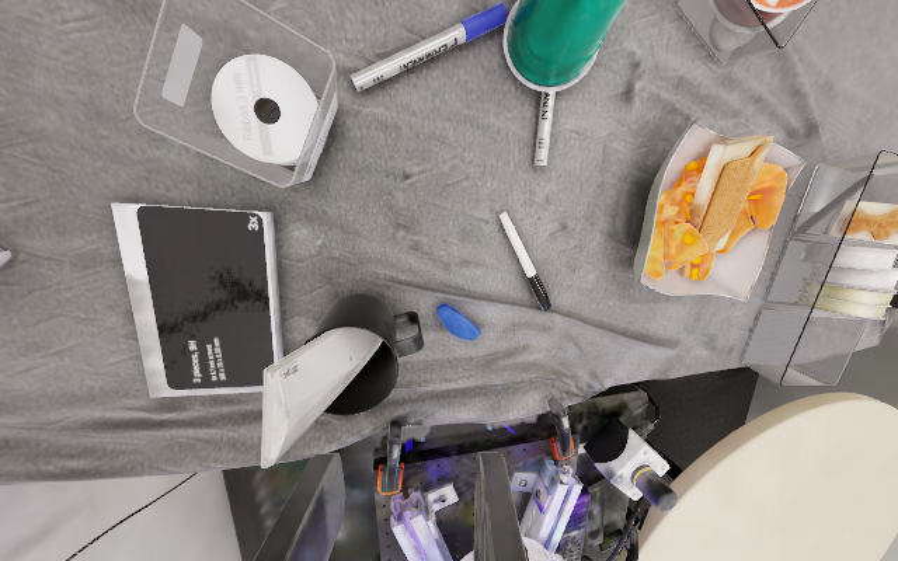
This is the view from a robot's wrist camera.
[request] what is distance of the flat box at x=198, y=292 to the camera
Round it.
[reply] 11in
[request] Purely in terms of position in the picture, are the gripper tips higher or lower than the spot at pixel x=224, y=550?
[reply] higher
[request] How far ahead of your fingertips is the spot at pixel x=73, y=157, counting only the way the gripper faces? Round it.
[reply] 8in
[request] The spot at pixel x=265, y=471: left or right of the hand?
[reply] left
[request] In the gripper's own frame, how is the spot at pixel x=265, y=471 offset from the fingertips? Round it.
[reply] left: 9in / down: 10in / forward: 9in
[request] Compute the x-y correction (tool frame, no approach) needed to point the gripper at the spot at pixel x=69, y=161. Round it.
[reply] left: 13in / up: 4in
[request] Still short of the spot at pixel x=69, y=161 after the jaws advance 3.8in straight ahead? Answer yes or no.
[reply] yes
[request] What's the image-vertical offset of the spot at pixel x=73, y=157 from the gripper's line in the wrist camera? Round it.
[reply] up: 5in
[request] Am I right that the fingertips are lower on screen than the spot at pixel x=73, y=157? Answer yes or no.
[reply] yes
